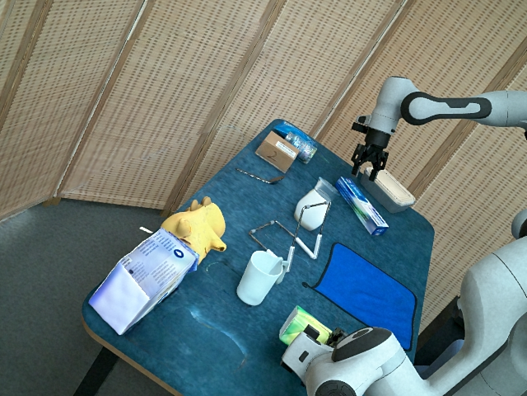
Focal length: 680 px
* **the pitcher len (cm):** 12
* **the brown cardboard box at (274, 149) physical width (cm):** 11
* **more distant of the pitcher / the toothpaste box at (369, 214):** toothpaste box
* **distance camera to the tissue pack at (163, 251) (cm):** 137
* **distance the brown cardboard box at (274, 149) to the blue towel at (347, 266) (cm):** 45
